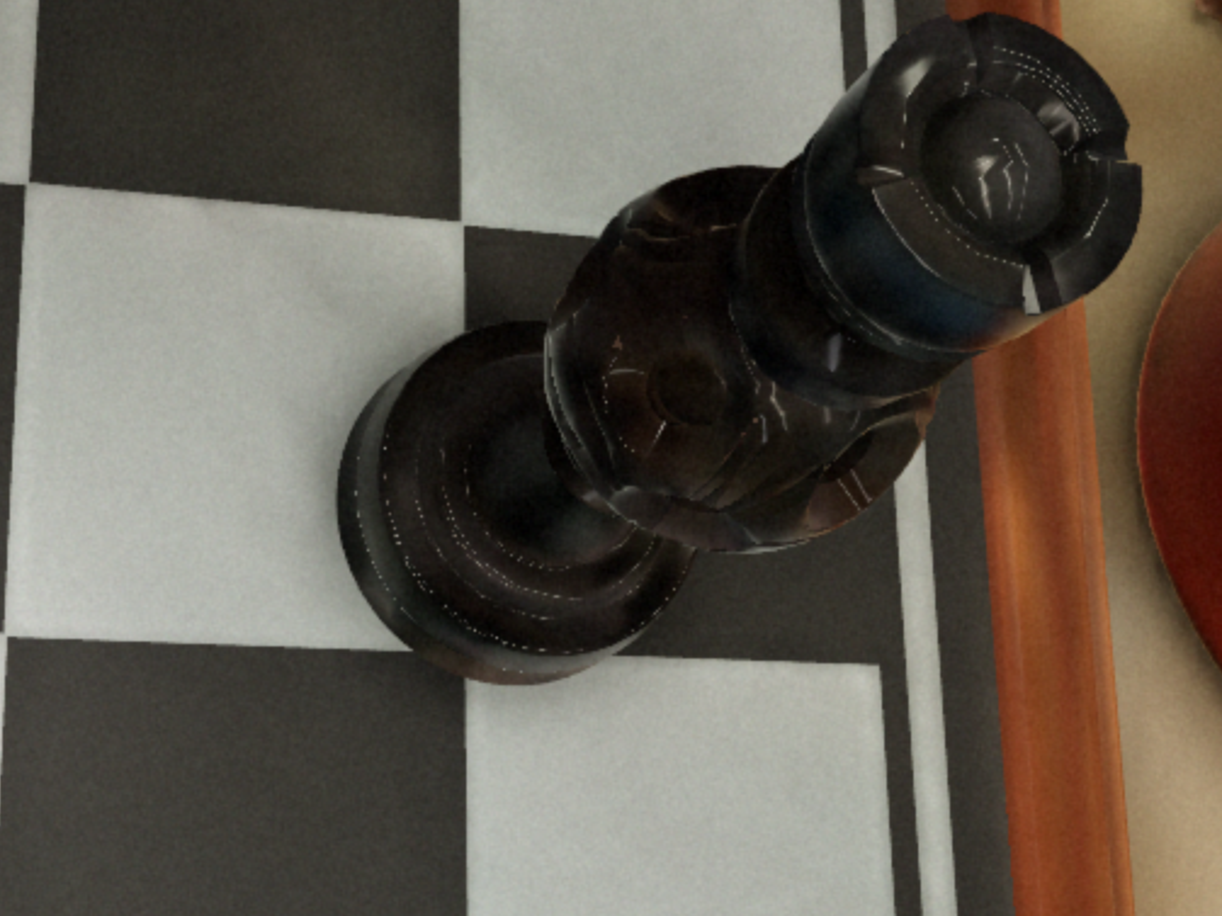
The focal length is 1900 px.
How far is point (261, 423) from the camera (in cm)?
16.6
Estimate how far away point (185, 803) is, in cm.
15.7
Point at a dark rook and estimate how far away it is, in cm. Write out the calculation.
Pixel: (635, 394)
Edges: (644, 192), (847, 522)
Size in the image = √((847 − 644)² + (522 − 192)²) = 387 px
Physical size ≈ 2.5 cm
Distance = focal length × physical size ÷ size in the image = 1900 × 2.5 ÷ 387 = 12.3 cm
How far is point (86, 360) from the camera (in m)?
0.163
